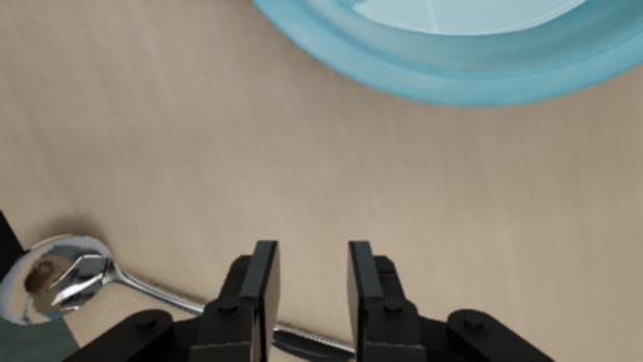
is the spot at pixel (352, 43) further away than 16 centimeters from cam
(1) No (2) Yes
(2) Yes
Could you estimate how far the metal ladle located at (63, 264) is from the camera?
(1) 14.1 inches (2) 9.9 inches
(1) 14.1 inches
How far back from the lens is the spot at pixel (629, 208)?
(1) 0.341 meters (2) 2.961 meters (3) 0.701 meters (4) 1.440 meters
(1) 0.341 meters
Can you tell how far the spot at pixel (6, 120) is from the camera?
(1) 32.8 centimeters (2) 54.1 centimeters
(1) 32.8 centimeters
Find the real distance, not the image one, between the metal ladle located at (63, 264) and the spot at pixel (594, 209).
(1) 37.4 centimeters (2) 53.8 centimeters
(1) 37.4 centimeters
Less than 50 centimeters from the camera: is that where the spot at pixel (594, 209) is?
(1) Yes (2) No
(1) Yes
